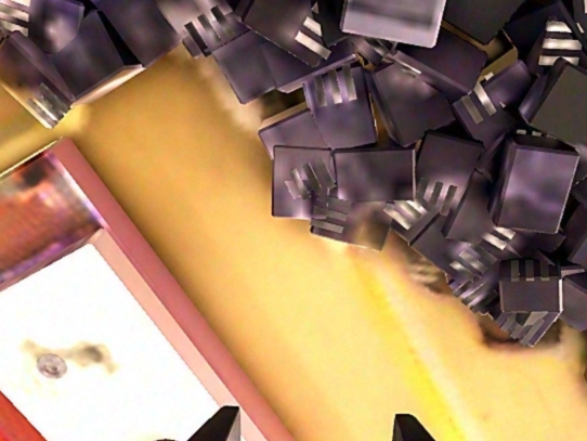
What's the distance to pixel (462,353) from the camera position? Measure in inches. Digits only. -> 6.7
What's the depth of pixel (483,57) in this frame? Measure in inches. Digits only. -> 5.0
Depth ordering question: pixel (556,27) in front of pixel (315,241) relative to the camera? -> yes
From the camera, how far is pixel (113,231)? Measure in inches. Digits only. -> 5.9
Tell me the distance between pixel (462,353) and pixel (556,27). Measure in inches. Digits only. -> 3.4
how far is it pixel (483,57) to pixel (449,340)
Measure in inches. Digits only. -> 2.9
